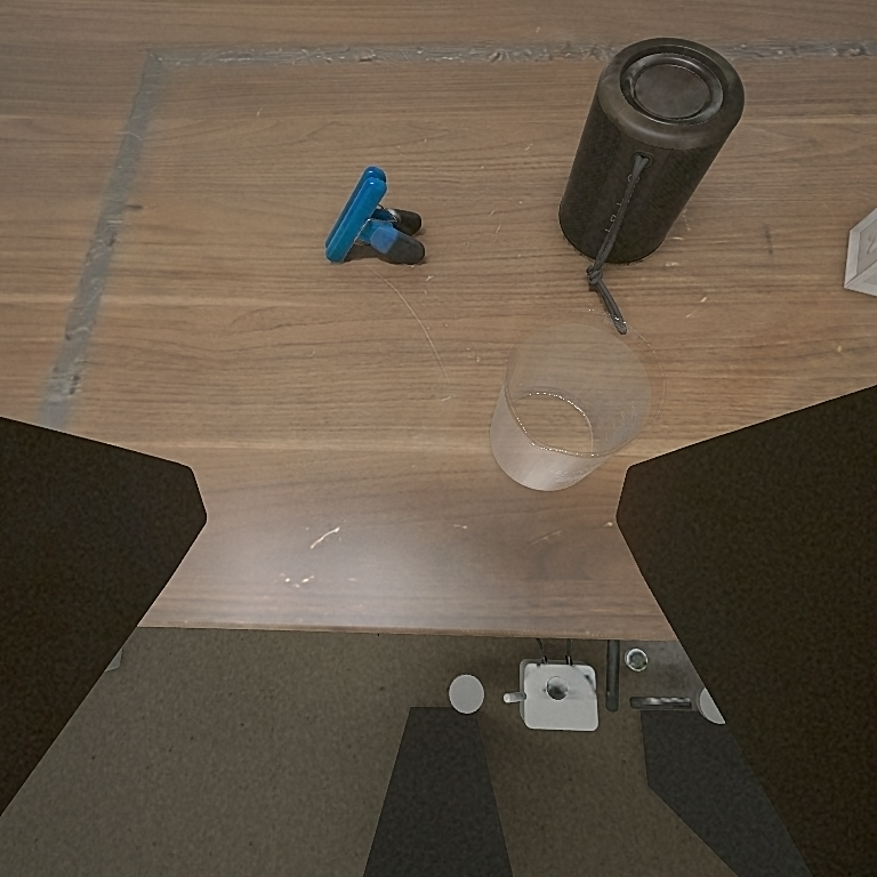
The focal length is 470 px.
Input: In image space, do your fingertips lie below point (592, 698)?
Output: no
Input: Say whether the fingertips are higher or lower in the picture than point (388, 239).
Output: lower
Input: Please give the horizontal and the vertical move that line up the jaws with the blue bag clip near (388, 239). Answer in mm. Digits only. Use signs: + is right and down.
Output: [-29, -2]
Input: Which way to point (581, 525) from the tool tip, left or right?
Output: right
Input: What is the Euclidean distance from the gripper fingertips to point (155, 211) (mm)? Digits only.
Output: 399
